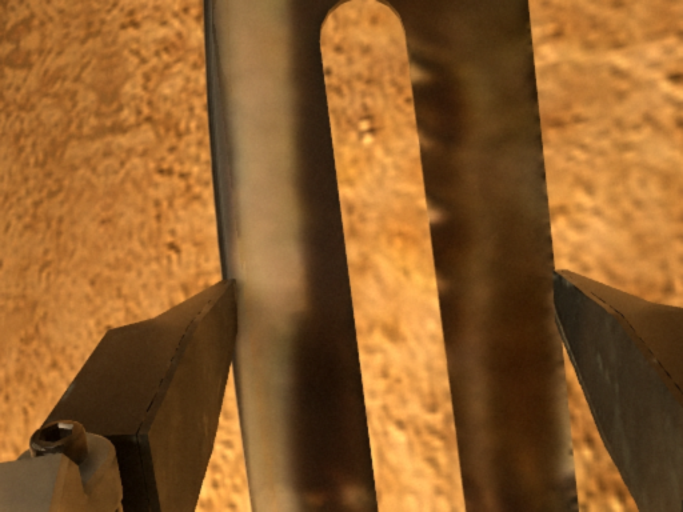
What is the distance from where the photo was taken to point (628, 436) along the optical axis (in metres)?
0.097

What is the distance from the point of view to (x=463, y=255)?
13.4 centimetres

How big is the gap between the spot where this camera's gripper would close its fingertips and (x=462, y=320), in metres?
0.014

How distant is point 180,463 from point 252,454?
44mm

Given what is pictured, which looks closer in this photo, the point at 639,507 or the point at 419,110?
the point at 639,507

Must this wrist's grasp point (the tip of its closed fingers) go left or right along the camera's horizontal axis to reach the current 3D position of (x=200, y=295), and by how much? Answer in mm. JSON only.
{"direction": "left", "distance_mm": 33}

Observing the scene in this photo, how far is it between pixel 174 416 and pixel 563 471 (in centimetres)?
7.6

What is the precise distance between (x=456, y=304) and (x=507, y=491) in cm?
3.5

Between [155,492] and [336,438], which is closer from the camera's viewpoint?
[155,492]

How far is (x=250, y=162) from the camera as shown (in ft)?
0.445

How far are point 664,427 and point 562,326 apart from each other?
4.4 centimetres

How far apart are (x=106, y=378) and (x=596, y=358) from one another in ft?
0.226

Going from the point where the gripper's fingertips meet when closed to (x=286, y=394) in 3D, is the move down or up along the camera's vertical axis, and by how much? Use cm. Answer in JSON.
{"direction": "down", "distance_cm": 1.9}

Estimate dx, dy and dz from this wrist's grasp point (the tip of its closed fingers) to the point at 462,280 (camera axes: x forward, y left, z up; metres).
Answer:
(-0.005, -0.012, 0.001)

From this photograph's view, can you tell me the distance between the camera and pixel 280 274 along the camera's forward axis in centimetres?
13.5

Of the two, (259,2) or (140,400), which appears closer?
(140,400)

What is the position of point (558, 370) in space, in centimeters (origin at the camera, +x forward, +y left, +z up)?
(13.3, -3.9, -2.0)

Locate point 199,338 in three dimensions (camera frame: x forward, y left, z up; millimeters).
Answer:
(105, 20, -12)

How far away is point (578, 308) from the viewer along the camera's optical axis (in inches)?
4.64

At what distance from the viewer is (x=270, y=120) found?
0.136 meters

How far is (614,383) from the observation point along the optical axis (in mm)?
102

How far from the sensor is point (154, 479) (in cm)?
8.1

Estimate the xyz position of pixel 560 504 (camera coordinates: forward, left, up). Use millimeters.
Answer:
(133, -39, -44)

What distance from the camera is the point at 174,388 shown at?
0.296 feet
